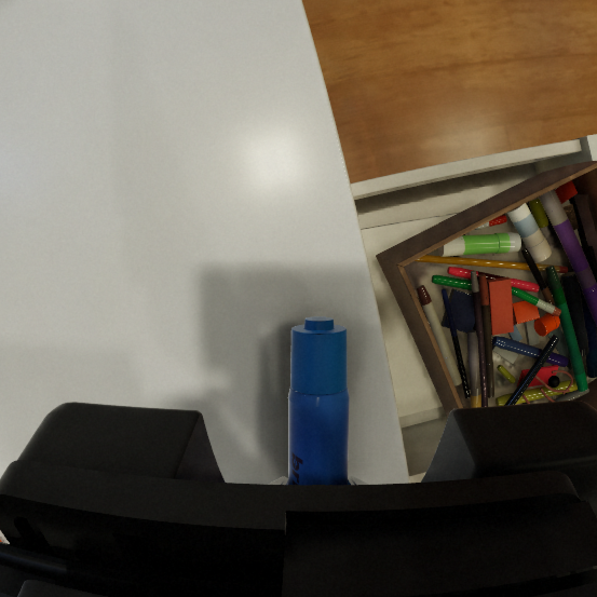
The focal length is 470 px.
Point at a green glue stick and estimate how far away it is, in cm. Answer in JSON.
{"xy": [506, 240], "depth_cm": 39.1}
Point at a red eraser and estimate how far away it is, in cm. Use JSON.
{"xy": [498, 293], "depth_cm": 39.9}
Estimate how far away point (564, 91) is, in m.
0.821
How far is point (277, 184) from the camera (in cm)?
14.7
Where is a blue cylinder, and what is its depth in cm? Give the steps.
Pixel: (329, 442)
Edge pixels: (288, 435), (348, 435)
Size in pixels = 348 - 288 = 60 px
Real size ≈ 1.8 cm
Depth = focal length · real size / size in pixels = 470 · 1.8 / 60 = 14.1 cm
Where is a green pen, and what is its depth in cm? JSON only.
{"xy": [580, 367], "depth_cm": 40.3}
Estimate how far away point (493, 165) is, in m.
0.409
